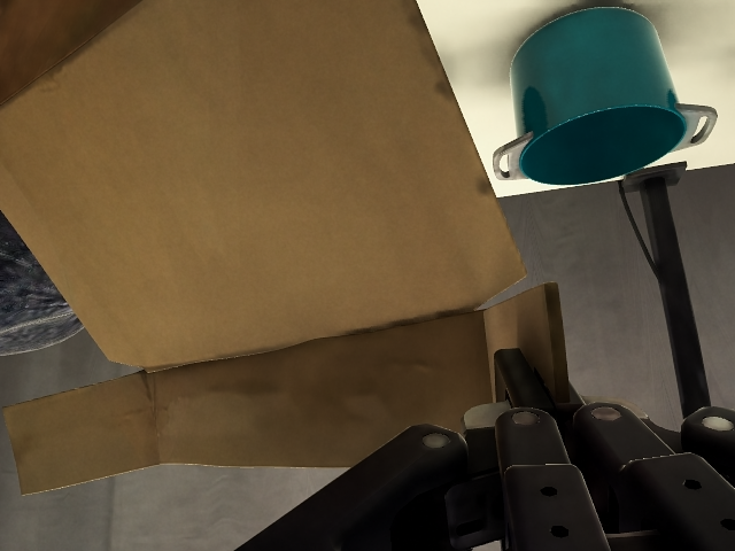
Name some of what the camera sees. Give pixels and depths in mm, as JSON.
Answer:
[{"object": "teal pot", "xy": [600, 76], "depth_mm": 395}]

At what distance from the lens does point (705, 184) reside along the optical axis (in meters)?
0.907

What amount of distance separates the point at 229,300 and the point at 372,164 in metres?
0.115

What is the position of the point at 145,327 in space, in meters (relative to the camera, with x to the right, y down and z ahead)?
(-0.125, 0.029, 0.346)

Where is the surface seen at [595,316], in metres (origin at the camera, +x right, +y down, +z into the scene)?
(0.334, 0.060, 0.904)

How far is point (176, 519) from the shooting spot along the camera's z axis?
97.9cm

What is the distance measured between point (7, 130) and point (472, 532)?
0.990 feet

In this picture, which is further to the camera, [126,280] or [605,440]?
[126,280]

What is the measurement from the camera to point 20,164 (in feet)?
1.039

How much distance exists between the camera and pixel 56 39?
0.897ft

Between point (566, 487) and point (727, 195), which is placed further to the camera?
point (727, 195)

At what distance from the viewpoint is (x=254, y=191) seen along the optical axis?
0.261 metres

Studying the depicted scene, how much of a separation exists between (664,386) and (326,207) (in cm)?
76.8

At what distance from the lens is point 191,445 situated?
35.1 cm

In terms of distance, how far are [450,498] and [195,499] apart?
38.07 inches

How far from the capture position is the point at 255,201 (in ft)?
0.864

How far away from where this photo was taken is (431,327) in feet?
0.833

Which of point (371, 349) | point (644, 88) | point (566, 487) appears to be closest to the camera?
point (566, 487)
